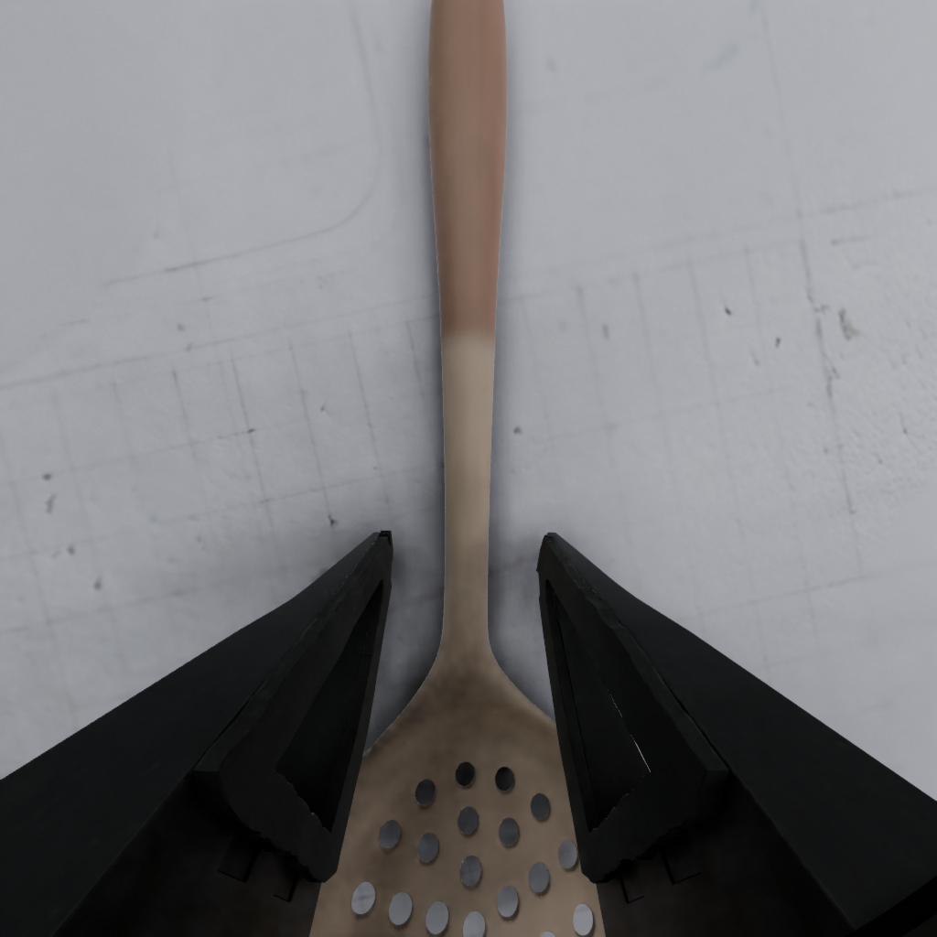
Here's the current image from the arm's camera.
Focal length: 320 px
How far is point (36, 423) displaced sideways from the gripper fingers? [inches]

Left: 5.5in

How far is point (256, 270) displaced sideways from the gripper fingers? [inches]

Left: 2.7in

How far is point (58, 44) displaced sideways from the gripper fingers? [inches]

Left: 5.1in

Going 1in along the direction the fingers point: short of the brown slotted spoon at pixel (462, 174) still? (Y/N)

Y

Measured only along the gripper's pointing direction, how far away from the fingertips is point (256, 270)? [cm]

About 5.2cm

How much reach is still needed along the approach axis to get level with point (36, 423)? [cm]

About 2.5cm

